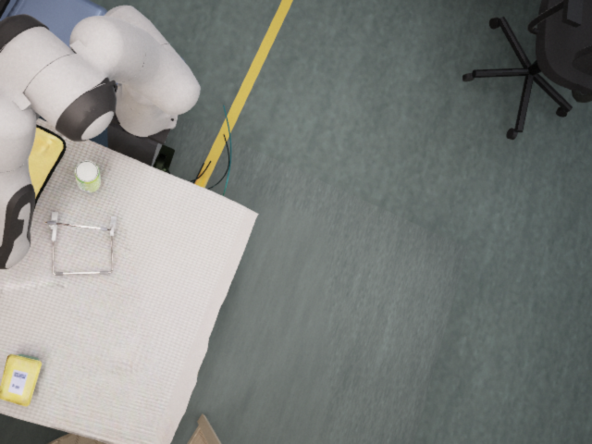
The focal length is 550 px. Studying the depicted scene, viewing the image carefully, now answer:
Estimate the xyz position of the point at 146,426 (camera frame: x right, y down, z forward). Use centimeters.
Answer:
(-38.1, 52.3, 140.4)

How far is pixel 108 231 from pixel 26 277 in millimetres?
223

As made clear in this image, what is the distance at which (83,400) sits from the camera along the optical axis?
53.78 inches

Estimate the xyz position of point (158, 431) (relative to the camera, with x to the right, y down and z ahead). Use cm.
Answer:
(-35.3, 53.8, 141.1)

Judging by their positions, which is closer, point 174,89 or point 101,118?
point 101,118

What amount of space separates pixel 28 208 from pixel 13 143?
18.3 centimetres

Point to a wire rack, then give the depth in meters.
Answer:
[54, 219], 1.387 meters

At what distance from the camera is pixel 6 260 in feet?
3.51

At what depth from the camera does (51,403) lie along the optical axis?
4.404 feet

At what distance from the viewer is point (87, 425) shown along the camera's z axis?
1361 millimetres

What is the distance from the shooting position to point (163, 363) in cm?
143.7

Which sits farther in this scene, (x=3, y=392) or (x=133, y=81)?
(x=3, y=392)

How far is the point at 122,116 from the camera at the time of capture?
1429 mm

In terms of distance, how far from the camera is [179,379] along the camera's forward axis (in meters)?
1.44

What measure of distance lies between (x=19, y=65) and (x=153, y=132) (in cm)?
65.1

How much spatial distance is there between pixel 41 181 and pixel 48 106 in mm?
623

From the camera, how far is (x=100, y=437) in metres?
1.37

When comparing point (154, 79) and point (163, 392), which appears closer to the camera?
point (154, 79)

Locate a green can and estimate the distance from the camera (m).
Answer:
(83, 174), 1.304 m
